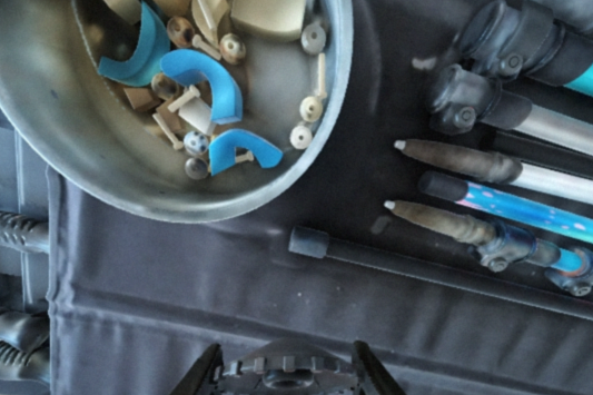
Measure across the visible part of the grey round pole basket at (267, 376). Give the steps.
Physical span ≈ 4.4 cm
Edges: (217, 368), (359, 368)
Span in the image = 359 − 217 = 142 px
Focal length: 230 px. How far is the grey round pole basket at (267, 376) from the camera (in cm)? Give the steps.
Distance from the camera = focal length × physical span / span in the image = 230 × 4.4 / 142 = 7.1 cm
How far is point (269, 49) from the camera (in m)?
0.13
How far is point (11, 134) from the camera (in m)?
0.22
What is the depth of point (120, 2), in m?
0.11
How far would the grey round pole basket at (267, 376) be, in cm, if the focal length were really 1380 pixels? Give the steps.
Distance from the camera = focal length × physical span / span in the image = 1380 × 4.4 / 142 = 42.8 cm
